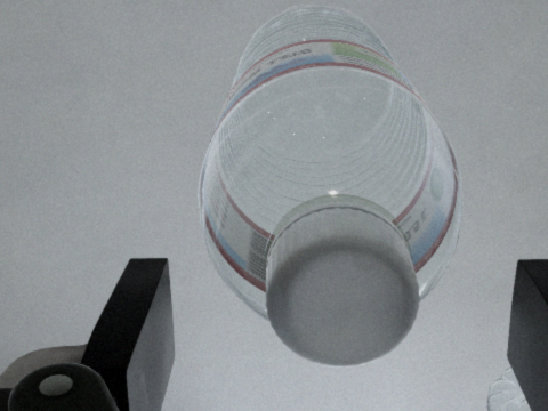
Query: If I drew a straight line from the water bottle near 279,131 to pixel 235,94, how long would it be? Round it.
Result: about 4 cm
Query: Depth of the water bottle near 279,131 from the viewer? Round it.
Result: about 16 cm
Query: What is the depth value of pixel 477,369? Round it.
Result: about 48 cm
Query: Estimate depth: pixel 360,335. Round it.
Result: about 14 cm
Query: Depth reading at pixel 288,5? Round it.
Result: about 31 cm
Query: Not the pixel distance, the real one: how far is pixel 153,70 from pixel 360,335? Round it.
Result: about 21 cm
